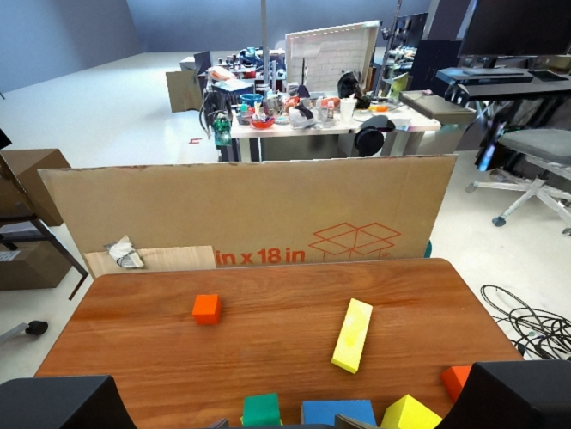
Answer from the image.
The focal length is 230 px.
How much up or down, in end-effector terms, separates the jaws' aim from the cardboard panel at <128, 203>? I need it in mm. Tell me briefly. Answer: Should be 108 mm up.
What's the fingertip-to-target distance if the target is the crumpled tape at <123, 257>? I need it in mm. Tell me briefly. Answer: Approximately 378 mm.
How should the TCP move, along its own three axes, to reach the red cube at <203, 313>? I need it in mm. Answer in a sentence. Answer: The gripper should go 91 mm left, 28 mm down and 172 mm forward.
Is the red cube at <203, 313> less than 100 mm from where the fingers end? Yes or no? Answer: no
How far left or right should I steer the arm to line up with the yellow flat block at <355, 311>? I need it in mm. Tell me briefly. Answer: Roughly 109 mm right.
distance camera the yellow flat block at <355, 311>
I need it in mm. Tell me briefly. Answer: Estimated at 313 mm.
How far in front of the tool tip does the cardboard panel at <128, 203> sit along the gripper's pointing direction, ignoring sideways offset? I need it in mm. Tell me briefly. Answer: 259 mm along the approach axis.
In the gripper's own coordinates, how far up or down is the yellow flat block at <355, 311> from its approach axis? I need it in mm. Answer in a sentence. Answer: You'd move 33 mm down.
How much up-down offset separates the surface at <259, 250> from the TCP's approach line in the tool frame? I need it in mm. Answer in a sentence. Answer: I'd say 25 mm up.
